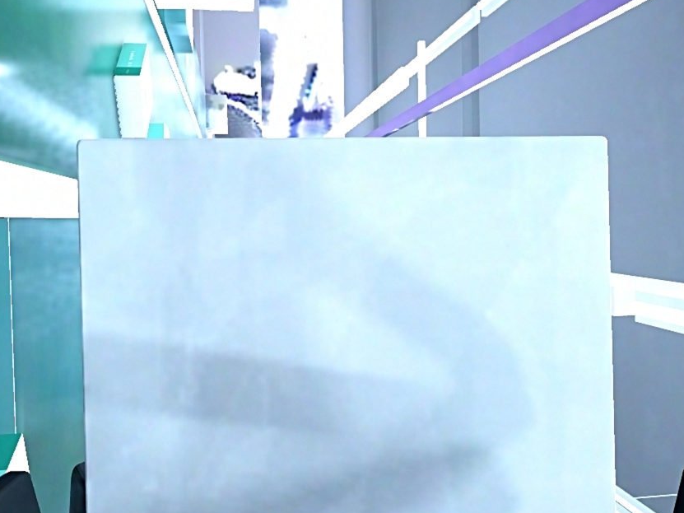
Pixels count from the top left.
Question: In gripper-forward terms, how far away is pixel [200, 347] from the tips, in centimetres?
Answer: 1.9

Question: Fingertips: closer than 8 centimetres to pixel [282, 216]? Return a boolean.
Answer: True

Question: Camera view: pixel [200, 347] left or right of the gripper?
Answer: left

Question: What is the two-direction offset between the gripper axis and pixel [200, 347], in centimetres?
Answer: left by 2.6, up by 1.5

